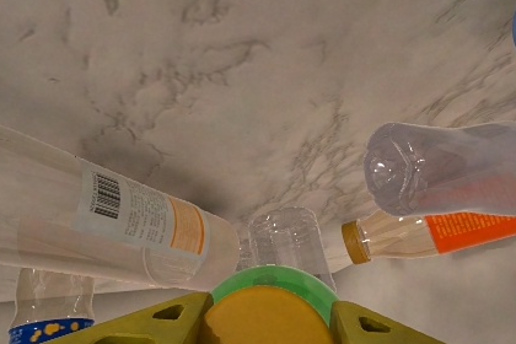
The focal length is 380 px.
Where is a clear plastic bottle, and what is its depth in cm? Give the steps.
Location: (75, 199)
Endpoints: (45, 270), (65, 151)
Apparent span = √((65 - 45)² + (270 - 151)²) = 121 px
Physical span ≈ 5.6 cm
Distance = focal length · physical span / apparent span = 380 · 5.6 / 121 = 17.6 cm
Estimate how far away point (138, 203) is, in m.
0.202
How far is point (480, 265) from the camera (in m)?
0.402
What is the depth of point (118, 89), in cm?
16.5
